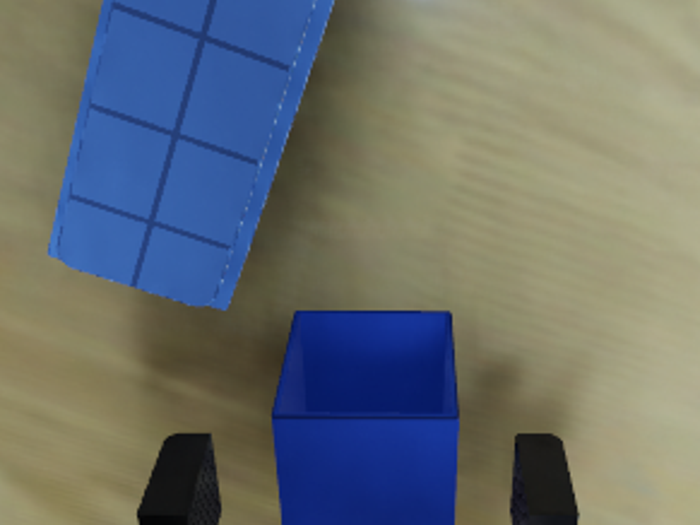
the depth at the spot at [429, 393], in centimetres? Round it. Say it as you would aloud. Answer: eighteen centimetres
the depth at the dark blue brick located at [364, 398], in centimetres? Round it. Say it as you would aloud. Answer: eighteen centimetres
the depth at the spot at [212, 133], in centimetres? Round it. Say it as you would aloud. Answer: thirteen centimetres
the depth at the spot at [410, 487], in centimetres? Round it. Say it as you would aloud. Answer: fifteen centimetres
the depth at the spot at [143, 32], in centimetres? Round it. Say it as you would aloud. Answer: twelve centimetres
